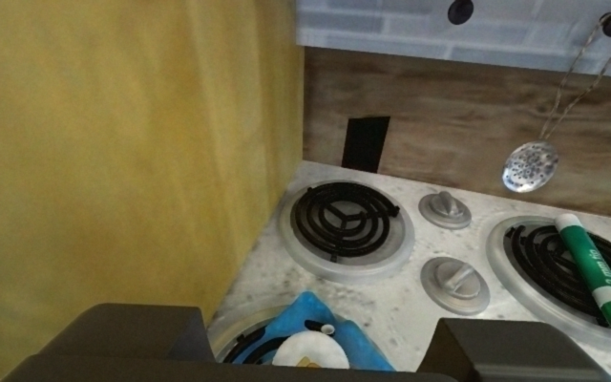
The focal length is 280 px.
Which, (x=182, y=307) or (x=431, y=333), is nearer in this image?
(x=182, y=307)

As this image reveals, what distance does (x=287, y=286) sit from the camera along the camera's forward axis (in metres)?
0.236

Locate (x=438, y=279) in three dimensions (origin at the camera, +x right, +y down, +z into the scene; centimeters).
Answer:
(11.0, 7.3, 23.3)

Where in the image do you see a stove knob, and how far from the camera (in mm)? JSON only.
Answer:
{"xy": [452, 273], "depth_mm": 237}

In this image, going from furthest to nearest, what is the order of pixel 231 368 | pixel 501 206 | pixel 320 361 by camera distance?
pixel 501 206 → pixel 320 361 → pixel 231 368

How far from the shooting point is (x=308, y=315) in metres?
0.200

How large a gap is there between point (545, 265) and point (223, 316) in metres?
0.272

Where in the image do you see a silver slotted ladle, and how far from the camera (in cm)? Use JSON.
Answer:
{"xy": [529, 185], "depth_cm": 27.2}

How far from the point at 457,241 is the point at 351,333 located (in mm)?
160

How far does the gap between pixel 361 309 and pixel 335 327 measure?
3.9cm

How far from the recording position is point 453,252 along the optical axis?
0.269 m

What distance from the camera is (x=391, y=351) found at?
19.9 cm

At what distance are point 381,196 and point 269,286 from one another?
14.8cm

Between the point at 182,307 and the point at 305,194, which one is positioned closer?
the point at 182,307

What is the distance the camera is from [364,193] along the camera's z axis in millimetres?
304

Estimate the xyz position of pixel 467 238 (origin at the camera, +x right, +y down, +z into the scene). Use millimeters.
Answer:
(162, 47, 283)

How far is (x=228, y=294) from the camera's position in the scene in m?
0.229

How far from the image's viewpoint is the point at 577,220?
0.837 feet

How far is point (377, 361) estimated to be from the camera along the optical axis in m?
0.170
